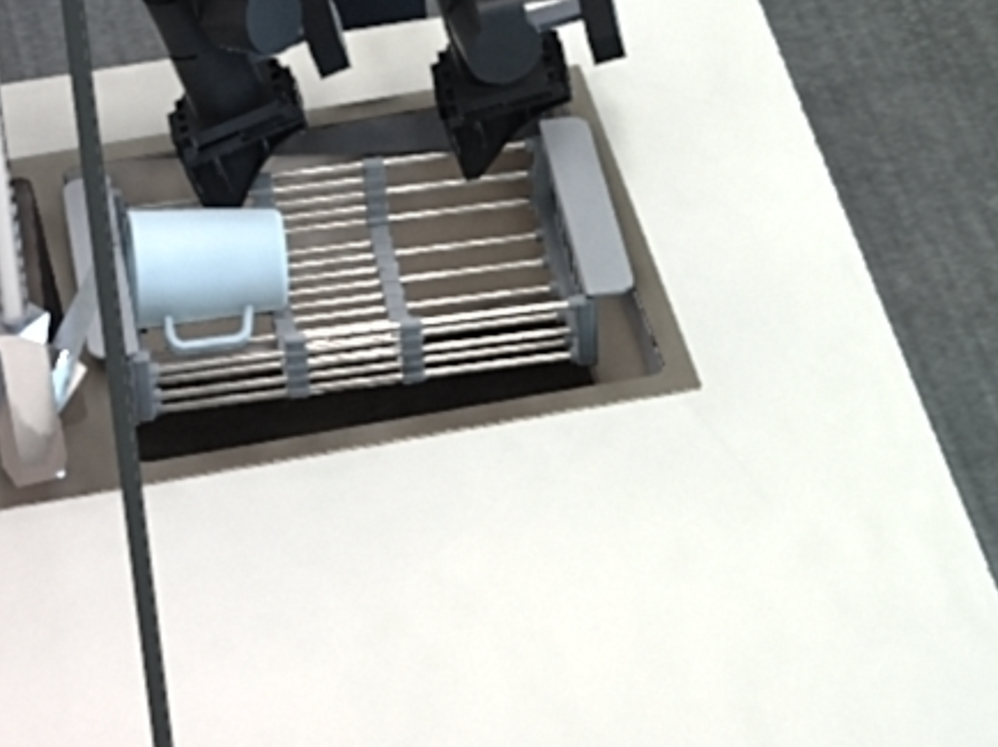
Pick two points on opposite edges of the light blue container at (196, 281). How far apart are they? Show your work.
Actual size ~ 10.6 cm
Edges: (206, 209), (206, 351)
Size in pixels = 351 - 209 = 142 px
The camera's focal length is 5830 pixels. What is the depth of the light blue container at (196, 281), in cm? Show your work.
Distance from the camera = focal length * actual size / size in pixels = 5830 * 10.6 / 142 = 435.2 cm
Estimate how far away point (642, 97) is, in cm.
444.4
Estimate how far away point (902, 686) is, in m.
3.896
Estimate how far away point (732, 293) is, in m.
4.245
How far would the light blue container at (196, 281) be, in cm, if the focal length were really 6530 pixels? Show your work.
Distance from the camera = focal length * actual size / size in pixels = 6530 * 10.6 / 142 = 487.5 cm
